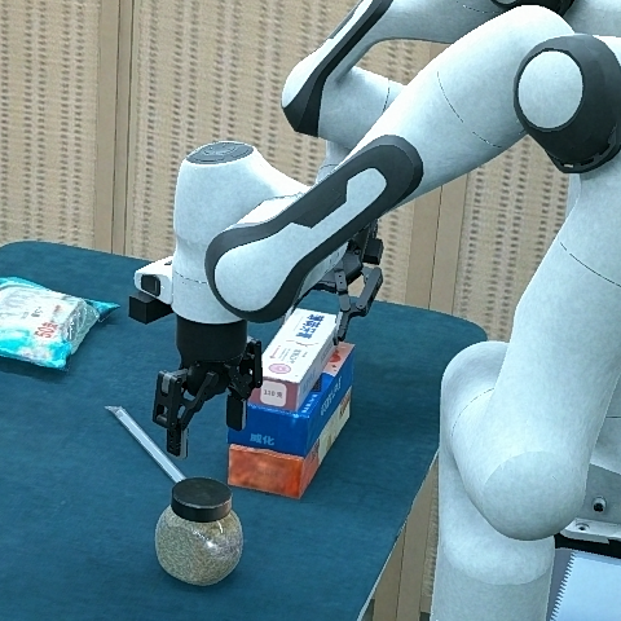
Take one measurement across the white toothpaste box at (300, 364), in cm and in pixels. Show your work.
Actual size ≈ 7.1 cm
Opposite edges: (269, 345), (319, 376)
Size in pixels = √((319 - 269)² + (376 - 345)²) = 59 px
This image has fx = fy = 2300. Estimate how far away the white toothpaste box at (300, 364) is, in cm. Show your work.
Depth = focal length · actual size / size in pixels = 2300 · 7.1 / 59 = 276.8 cm
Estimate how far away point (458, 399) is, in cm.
214.6
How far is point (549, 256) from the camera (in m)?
2.07
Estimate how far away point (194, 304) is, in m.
2.36
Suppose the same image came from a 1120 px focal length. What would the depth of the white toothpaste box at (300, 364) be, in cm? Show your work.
Depth = focal length · actual size / size in pixels = 1120 · 7.1 / 59 = 134.8 cm
